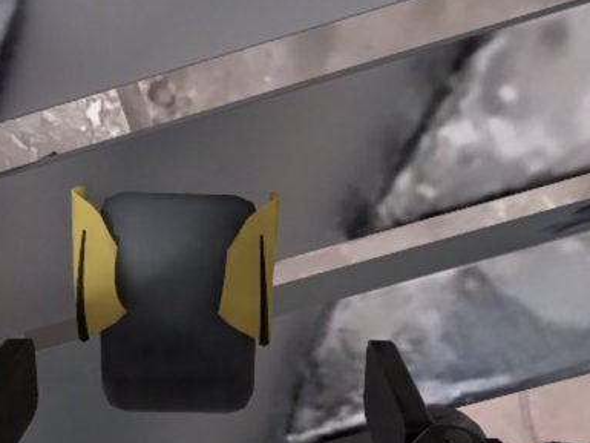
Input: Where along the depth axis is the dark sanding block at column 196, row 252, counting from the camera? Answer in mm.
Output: 175 millimetres
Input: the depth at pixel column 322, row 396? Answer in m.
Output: 0.209 metres
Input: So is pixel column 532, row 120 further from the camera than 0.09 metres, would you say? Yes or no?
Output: yes
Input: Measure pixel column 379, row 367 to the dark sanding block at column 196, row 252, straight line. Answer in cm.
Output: 6.6 centimetres
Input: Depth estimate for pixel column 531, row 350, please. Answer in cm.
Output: 21.0 centimetres
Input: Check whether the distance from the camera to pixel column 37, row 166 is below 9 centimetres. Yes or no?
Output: no
